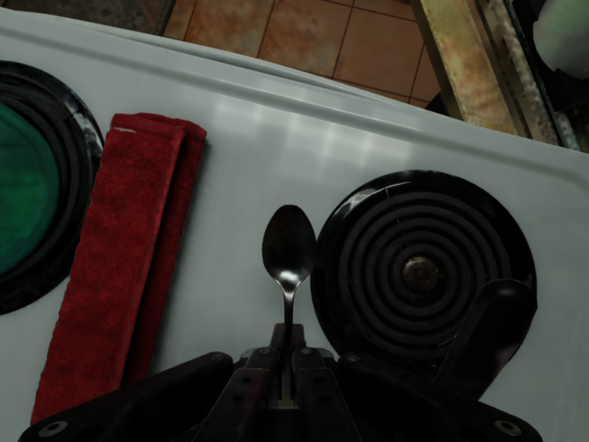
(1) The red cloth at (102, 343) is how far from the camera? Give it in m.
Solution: 0.205 m
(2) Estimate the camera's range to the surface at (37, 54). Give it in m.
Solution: 0.257 m
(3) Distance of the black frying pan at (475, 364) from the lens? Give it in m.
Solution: 0.145 m
